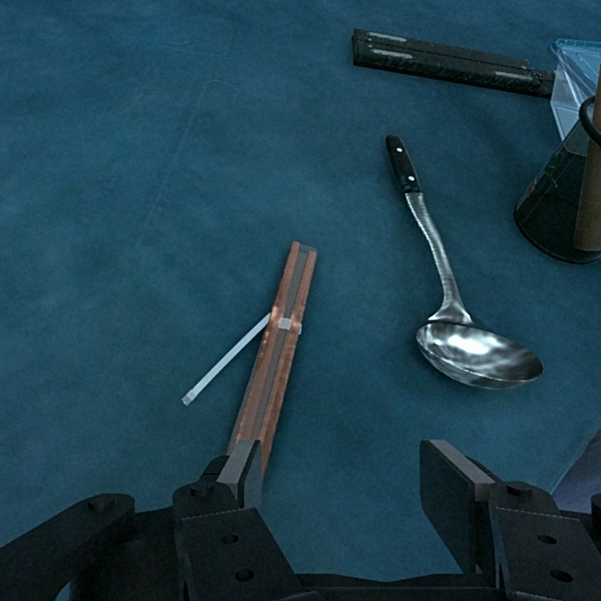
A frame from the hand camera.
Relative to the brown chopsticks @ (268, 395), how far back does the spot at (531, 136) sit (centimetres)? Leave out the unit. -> 21.9
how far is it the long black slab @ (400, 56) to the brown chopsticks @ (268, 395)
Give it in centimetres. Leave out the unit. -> 43.0
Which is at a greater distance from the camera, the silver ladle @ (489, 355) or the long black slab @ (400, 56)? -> long black slab
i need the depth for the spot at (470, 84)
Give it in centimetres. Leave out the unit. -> 49.7
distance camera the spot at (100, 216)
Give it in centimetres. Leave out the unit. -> 30.3
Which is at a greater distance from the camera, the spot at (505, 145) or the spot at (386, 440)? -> spot at (505, 145)
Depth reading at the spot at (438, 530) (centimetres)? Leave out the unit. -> 11.6
